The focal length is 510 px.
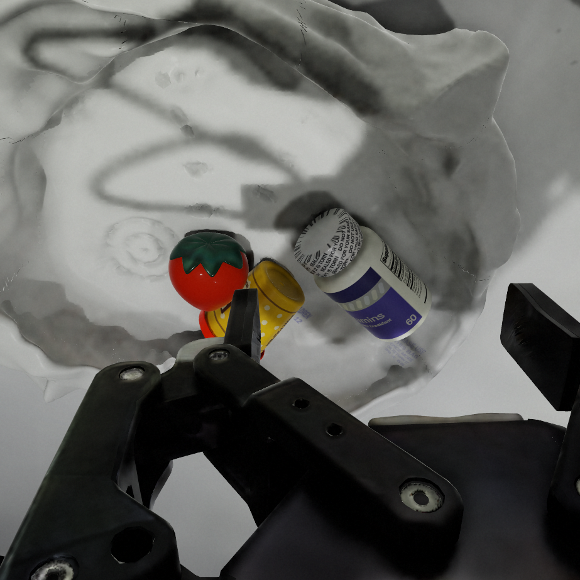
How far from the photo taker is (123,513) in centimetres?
7.6

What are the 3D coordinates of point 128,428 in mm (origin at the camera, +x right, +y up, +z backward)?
(-30, -25, -94)

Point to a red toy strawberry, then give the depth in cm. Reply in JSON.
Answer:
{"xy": [217, 273], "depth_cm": 28.4}

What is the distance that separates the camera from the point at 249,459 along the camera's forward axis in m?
0.10

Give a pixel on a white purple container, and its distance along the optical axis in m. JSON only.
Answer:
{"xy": [375, 269], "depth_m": 0.286}

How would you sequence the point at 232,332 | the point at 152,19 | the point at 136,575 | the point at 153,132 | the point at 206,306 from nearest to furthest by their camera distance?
the point at 136,575 → the point at 232,332 → the point at 152,19 → the point at 153,132 → the point at 206,306

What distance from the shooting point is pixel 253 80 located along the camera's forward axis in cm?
25.9

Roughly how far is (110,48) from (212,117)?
0.07m

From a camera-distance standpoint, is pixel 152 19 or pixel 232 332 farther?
pixel 152 19

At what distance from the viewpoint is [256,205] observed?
11.94 inches

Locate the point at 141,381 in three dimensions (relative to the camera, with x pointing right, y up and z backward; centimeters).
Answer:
(-3.1, -1.9, -10.8)

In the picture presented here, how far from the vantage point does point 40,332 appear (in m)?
0.29

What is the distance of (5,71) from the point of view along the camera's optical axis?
0.22 m

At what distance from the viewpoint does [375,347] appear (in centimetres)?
34.9

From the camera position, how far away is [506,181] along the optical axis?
241 millimetres

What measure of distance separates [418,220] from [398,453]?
0.22 metres

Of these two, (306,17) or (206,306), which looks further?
(206,306)

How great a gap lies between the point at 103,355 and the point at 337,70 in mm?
217

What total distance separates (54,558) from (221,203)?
247mm
